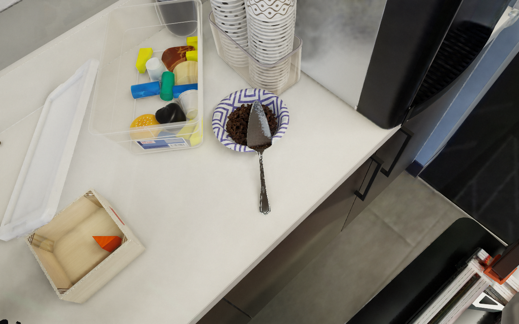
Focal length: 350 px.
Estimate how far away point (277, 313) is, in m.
1.342
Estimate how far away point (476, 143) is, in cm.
161.0
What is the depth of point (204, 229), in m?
0.626
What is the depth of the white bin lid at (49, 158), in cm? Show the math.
True size ≈ 34.0 cm
Edges: (21, 236), (84, 62)
Size in the image = sqrt((84 - 21)^2 + (236 - 62)^2) = 185 px
Depth = focal length * true size / size in the image = 350 * 34.0 / 185 = 64.3 cm
